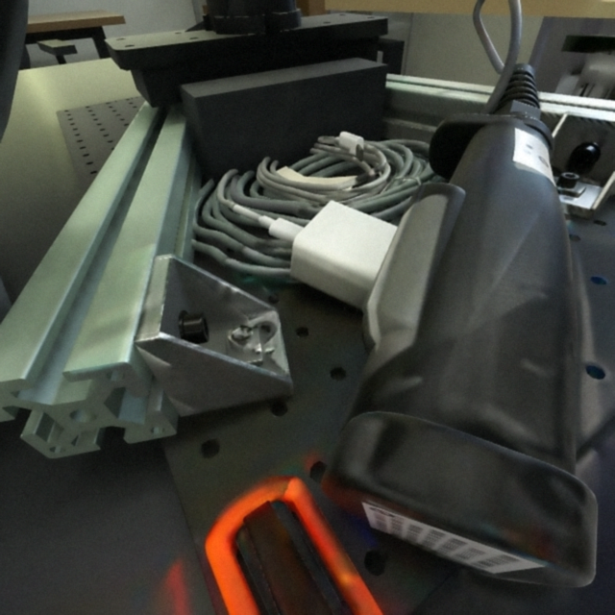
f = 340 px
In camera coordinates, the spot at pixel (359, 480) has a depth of 0.058 meters.
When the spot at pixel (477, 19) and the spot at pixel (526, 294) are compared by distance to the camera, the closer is the spot at pixel (526, 294).
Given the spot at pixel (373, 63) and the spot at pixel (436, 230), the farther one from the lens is the spot at pixel (373, 63).
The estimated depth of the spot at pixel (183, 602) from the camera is 0.091 meters.
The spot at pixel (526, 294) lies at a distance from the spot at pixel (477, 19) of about 0.280 meters.
